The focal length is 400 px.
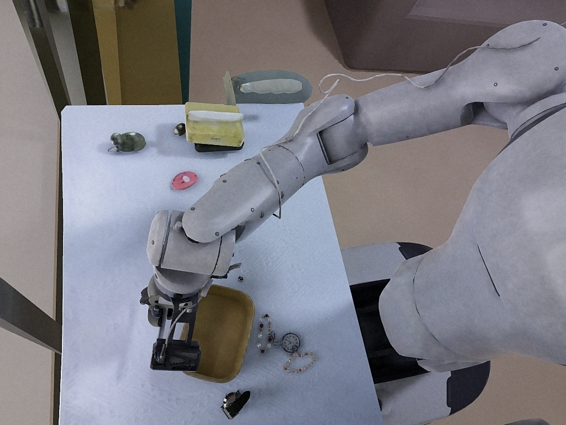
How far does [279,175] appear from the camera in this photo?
562 millimetres

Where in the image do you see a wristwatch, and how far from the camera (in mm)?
[234,402], 689 mm

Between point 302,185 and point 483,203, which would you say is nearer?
point 483,203

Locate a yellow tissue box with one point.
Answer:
(210, 116)

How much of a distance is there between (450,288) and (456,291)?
14mm

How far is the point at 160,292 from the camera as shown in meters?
0.594

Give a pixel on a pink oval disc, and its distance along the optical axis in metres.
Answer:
(185, 179), 0.895 metres

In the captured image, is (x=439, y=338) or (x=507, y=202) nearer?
(x=507, y=202)

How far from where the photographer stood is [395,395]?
121.9 centimetres

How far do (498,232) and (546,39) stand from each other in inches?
10.27

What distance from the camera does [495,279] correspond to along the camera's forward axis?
1.535 ft

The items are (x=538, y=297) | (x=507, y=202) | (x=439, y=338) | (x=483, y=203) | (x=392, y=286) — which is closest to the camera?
(x=538, y=297)

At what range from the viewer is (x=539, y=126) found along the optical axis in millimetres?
463

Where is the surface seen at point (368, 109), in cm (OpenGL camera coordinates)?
(13.4, 16.1, -62.6)

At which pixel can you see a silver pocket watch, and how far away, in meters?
[289, 341], 0.819 meters

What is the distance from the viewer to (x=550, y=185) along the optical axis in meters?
0.421

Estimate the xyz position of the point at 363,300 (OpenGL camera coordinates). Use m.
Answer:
(0.314, -0.342, -1.544)

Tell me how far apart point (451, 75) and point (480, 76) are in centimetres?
4.1

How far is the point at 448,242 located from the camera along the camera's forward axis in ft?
2.210

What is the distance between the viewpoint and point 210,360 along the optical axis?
2.507 ft

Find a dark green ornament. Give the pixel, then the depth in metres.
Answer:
[139, 140], 0.880 metres

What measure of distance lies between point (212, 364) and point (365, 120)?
1.734 feet
